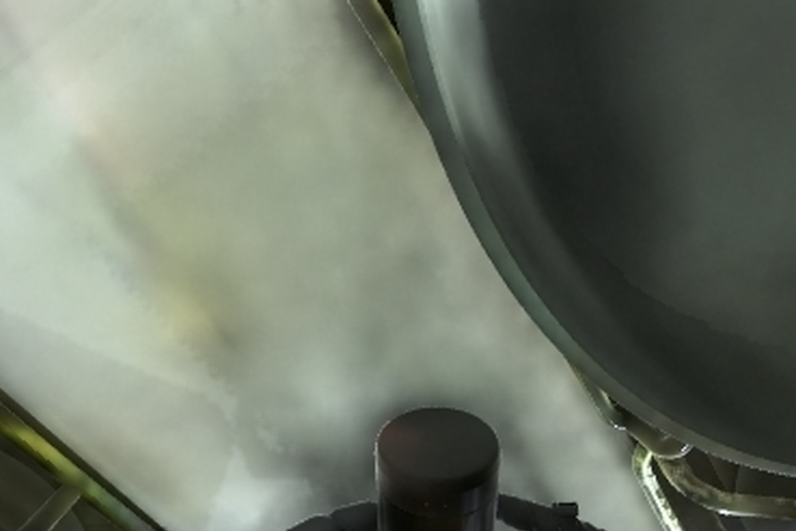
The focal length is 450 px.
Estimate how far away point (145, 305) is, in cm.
14.7
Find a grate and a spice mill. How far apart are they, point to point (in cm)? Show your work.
Grate: at (22, 439), depth ≈ 15.3 cm
Spice mill: at (413, 465), depth ≈ 13.5 cm
Offset across the image ≈ 13.3 cm
Depth offset = 15.3 - 13.5 = 1.8 cm
Distance = √(offset across the image² + depth offset²) = √(13.3² + 1.8²) = 13.4 cm
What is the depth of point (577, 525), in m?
0.16
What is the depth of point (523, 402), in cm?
17.2
